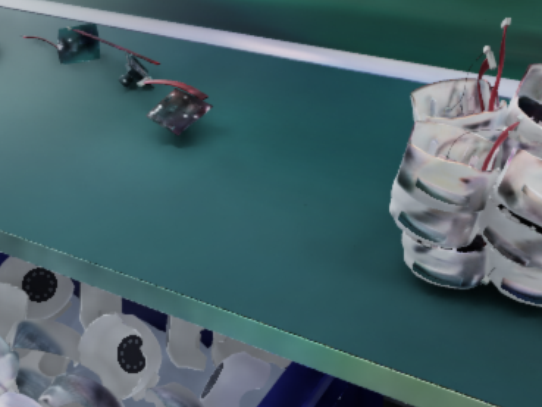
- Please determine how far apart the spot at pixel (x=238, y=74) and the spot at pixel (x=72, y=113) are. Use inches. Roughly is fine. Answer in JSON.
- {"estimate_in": 8}
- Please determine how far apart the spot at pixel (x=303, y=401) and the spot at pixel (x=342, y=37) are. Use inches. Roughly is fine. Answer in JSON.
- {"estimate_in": 21}
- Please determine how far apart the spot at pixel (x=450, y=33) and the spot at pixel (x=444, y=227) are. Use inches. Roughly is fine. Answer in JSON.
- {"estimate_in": 19}
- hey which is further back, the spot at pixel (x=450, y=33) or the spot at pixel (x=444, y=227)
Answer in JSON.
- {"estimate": "spot at pixel (x=450, y=33)"}
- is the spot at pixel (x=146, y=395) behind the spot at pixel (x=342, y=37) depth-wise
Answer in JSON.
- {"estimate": false}
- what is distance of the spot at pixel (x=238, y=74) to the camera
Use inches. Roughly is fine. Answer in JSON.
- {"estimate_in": 38}
